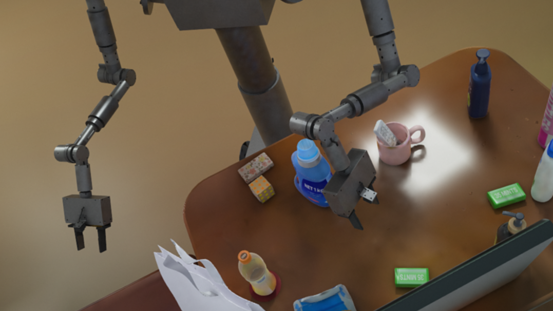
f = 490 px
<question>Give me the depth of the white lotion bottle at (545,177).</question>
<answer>about 1.23 metres</answer>
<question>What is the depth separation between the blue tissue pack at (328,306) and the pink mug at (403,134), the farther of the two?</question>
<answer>about 0.28 metres</answer>
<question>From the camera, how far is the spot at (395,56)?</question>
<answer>about 1.31 metres</answer>
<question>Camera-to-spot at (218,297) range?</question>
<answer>about 1.04 metres</answer>
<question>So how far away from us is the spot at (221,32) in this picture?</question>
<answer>about 1.52 metres</answer>
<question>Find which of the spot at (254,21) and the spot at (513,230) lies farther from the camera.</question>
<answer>the spot at (254,21)</answer>
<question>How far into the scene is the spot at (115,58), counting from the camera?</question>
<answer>about 1.67 metres</answer>
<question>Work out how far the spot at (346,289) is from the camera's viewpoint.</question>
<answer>about 1.27 metres</answer>
